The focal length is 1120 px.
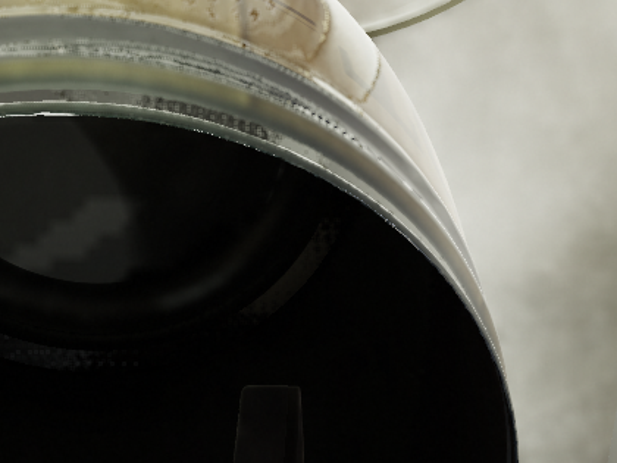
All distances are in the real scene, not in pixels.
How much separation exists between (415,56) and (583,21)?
0.032 m

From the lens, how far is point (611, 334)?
0.236m

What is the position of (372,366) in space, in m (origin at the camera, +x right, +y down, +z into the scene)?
(0.010, 0.021, 0.177)

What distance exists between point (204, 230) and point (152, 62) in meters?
0.112

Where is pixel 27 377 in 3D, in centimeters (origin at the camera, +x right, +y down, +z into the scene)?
(-5.0, 2.6, 20.1)

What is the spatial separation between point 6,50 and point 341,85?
0.112 feet

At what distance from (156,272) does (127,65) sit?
11.8 centimetres

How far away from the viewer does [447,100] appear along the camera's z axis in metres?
0.208

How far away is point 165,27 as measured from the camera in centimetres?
10.3

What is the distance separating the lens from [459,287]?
0.102 meters

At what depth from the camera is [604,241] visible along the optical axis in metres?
0.226

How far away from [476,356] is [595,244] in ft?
0.322

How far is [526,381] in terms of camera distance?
239mm

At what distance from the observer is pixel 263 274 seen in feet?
0.683

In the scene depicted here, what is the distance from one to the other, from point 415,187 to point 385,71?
0.028 metres

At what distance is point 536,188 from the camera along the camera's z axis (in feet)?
0.717

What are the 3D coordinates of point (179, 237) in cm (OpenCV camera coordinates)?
(-2.4, 0.1, 20.7)

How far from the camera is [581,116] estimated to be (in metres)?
0.213
